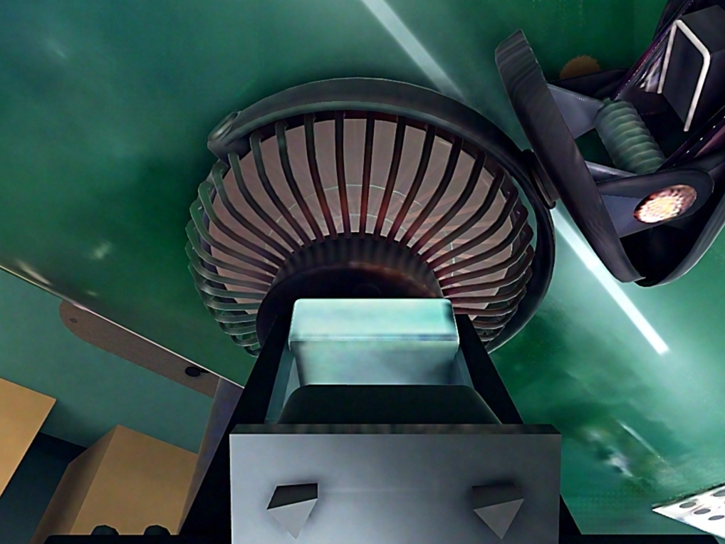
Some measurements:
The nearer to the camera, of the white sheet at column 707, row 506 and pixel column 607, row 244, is pixel column 607, row 244.
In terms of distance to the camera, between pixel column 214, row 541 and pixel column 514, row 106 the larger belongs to pixel column 514, row 106.
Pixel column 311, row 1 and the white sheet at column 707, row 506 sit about 581 mm from each other.
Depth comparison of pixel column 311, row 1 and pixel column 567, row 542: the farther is pixel column 311, row 1.
